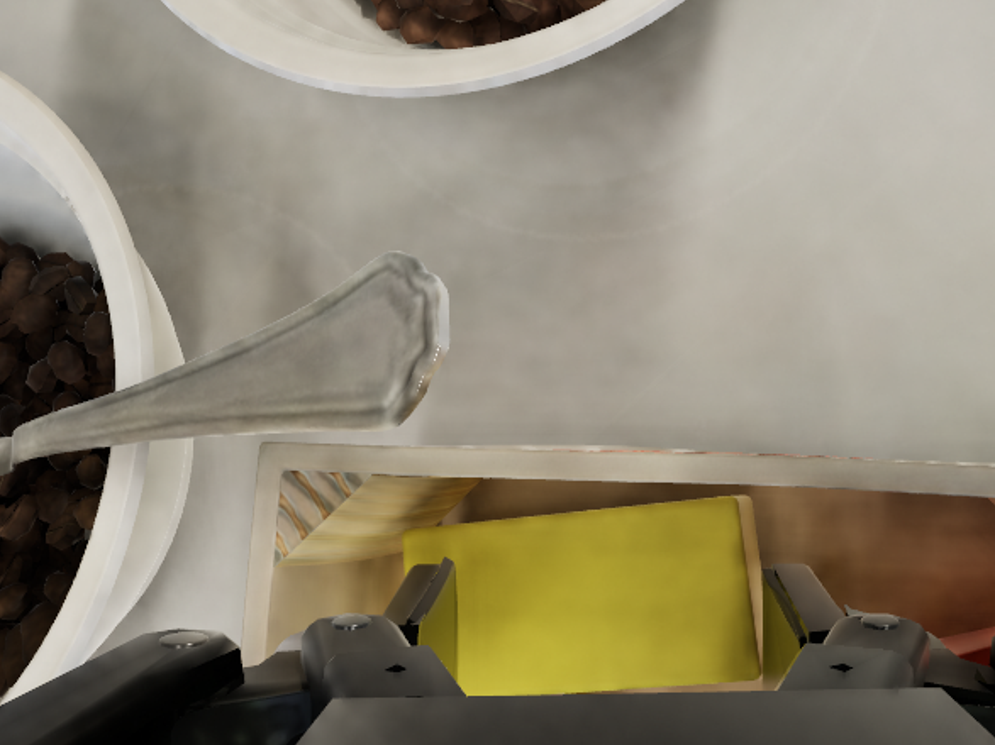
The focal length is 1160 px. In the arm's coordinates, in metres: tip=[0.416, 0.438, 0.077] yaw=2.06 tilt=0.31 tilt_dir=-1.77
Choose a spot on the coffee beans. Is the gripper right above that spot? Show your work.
Coffee beans: at (38, 292)
Going straight down, the gripper lands at: (614, 621)
Error right in the image ≈ -0.134 m
Error up in the image ≈ 0.066 m
Image right, in the arm's axes = (cos(yaw), sin(yaw)) = (cos(2.06), sin(2.06)) = (-0.470, 0.883)
Image up, in the arm's axes = (-sin(yaw), cos(yaw)) = (-0.883, -0.470)
Move = error right × image right + error up × image up = -0.134 × (-0.470, 0.883) + 0.066 × (-0.883, -0.470) = (0.005, -0.149) m
Goal = tip + move = (0.416, 0.438) + (0.005, -0.149) = (0.421, 0.289) m
Length of the move = √(0.005² + (-0.149)²) = 0.149 m
Lined up (within 0.02 m)? 0.149 ≥ 0.02, so no
